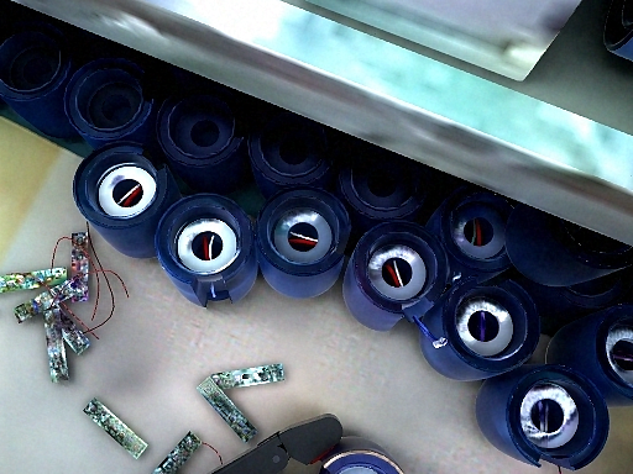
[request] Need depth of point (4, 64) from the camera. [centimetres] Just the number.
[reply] 63.4
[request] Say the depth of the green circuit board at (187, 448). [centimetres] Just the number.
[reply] 62.8
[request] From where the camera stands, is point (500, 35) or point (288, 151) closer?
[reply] point (500, 35)
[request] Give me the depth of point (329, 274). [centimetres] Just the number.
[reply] 57.8
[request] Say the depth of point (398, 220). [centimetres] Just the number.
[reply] 57.6
